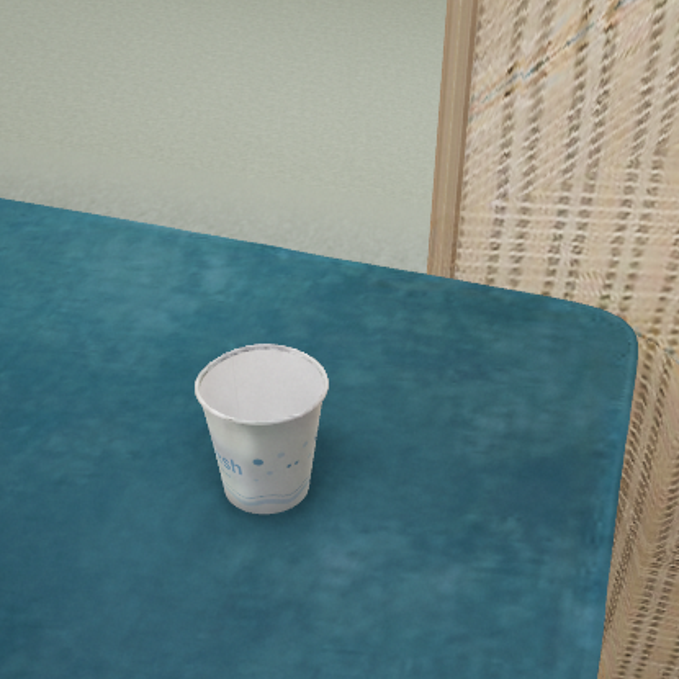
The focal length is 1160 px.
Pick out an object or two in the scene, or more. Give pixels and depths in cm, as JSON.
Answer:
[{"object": "white cup", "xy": [259, 391], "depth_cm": 80.8}]

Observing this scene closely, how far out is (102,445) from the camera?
846 mm

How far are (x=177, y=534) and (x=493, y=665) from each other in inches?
8.95

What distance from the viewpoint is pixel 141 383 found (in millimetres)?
903

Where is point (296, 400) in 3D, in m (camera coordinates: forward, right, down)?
(0.804, -0.028, 0.042)

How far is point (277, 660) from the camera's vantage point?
69.1 centimetres

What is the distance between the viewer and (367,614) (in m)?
0.719

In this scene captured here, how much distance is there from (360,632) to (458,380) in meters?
0.266

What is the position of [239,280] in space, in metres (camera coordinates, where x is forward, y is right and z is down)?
(1.019, -0.082, -0.048)

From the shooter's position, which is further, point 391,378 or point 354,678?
point 391,378

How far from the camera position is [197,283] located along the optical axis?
39.87 inches

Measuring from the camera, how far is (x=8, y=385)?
899 mm

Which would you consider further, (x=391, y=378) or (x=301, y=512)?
(x=391, y=378)

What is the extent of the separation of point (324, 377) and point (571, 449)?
0.207 m

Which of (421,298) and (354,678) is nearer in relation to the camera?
(354,678)

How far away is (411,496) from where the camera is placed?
80.6cm

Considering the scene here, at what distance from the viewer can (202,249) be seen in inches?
41.59
